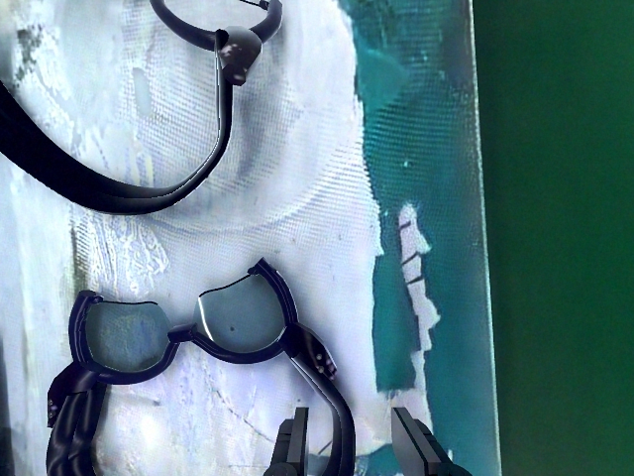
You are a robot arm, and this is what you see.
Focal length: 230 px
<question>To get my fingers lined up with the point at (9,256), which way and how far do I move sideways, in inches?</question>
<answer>7.8 in left.</answer>
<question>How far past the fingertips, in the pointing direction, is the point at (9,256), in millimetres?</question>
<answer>Approximately 9 mm.</answer>
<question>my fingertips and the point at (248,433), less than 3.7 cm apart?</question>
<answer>No.</answer>
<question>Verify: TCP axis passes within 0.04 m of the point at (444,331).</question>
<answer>No.</answer>
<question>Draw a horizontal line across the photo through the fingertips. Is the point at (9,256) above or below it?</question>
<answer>Above.</answer>
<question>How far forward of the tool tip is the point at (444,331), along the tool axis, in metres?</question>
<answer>Approximately 0.007 m.</answer>
